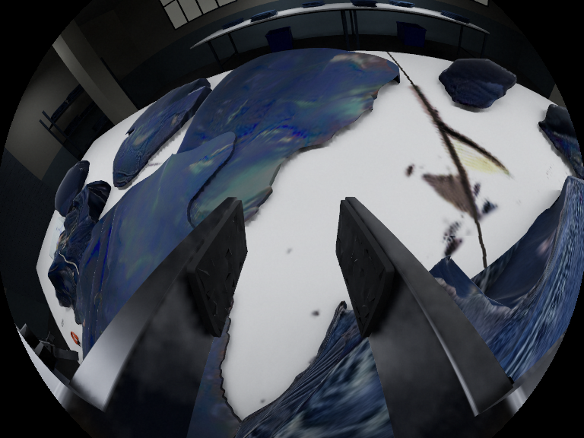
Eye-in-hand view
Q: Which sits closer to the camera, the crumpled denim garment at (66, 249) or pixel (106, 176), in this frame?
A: the crumpled denim garment at (66, 249)
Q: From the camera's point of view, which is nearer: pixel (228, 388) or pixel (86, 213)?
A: pixel (228, 388)
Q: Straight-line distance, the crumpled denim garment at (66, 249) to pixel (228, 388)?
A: 63.9cm
